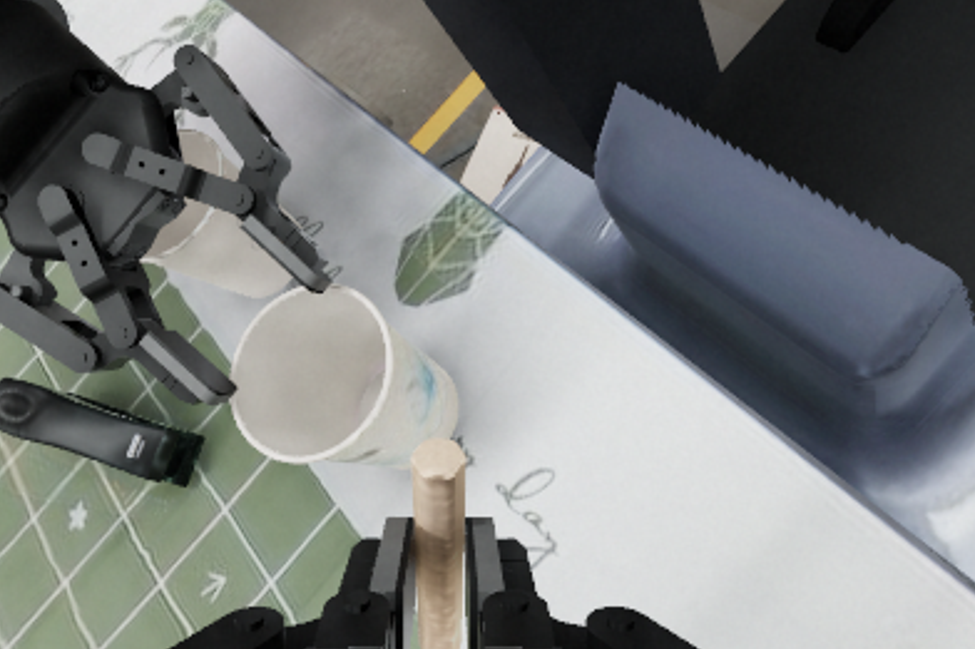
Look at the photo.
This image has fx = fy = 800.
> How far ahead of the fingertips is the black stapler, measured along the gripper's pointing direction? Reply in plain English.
22.1 cm or so.
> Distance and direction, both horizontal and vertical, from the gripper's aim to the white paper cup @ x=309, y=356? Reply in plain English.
6.2 cm left and 0.9 cm up in the gripper's own frame.
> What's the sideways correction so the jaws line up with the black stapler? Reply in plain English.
19.1 cm left, roughly.
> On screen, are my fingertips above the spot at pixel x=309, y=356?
No.
